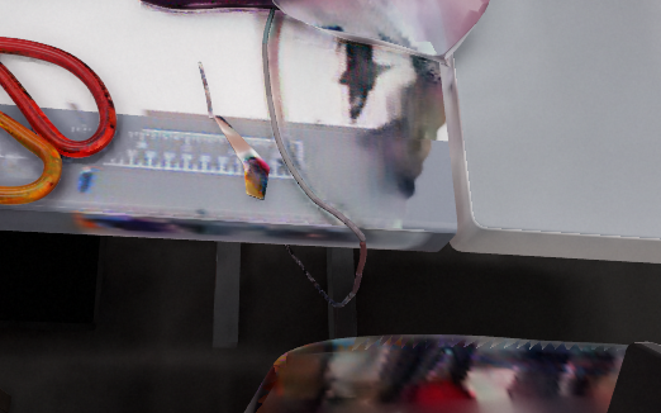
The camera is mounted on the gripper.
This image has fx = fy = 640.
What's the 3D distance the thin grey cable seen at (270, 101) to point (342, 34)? ~2.6 in
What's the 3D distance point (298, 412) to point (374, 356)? ~3.7 in
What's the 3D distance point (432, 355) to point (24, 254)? ~26.4 in
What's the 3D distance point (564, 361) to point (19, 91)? ~23.6 in
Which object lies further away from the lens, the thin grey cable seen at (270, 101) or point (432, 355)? point (432, 355)
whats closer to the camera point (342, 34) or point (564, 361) point (342, 34)
